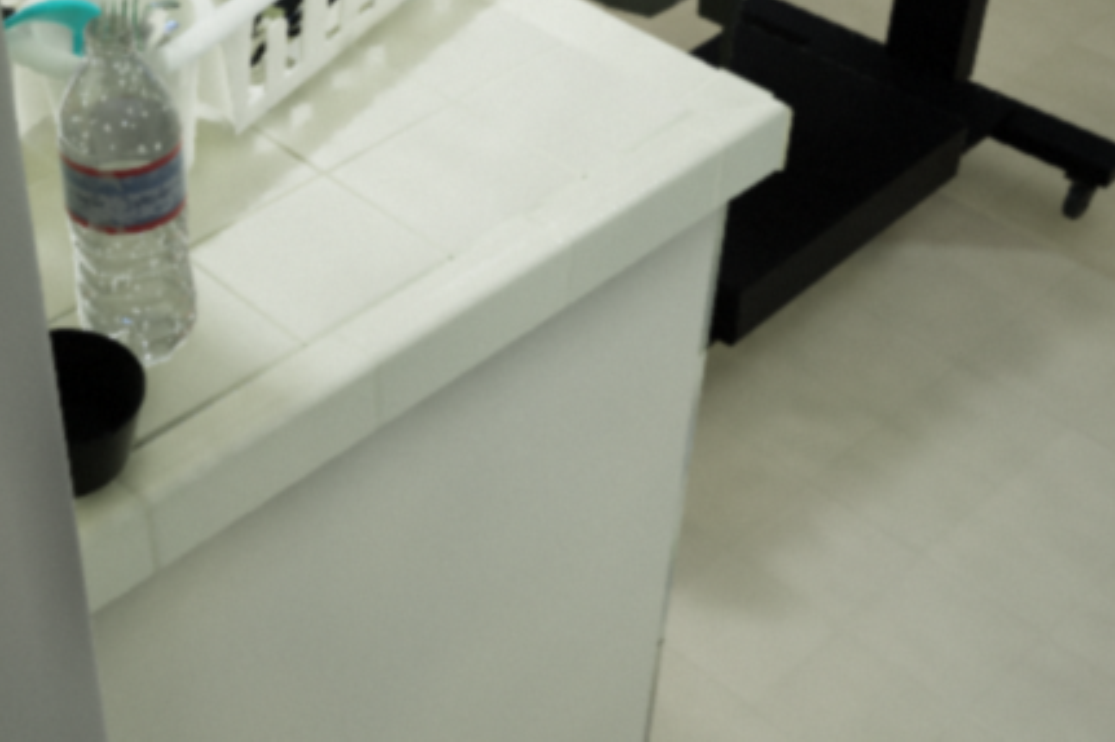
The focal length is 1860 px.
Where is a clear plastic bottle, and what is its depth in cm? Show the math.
Pixel: (151, 314)
Endpoints: (62, 196), (188, 183)
Size in the image = √((188 - 62)² + (196 - 183)²) = 127 px
Real size ≈ 6.3 cm
Distance = focal length × real size / size in the image = 1860 × 6.3 / 127 = 92.3 cm
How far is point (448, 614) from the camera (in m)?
1.214
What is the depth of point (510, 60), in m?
1.207
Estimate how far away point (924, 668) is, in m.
1.944
